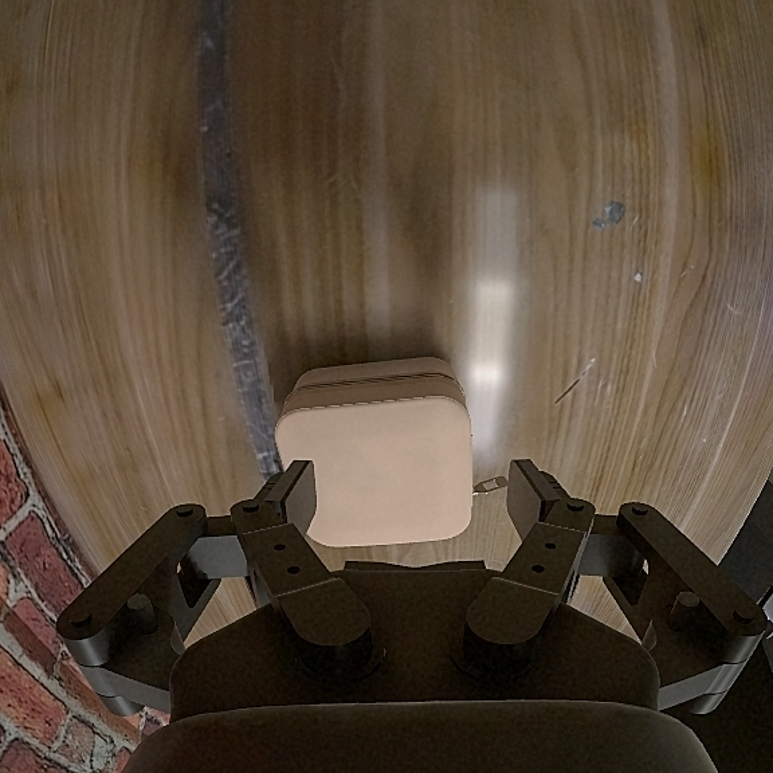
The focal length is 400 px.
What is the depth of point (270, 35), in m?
0.147
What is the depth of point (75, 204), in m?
0.180
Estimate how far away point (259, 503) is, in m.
0.106
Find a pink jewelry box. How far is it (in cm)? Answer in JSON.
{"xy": [350, 420], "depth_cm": 18.7}
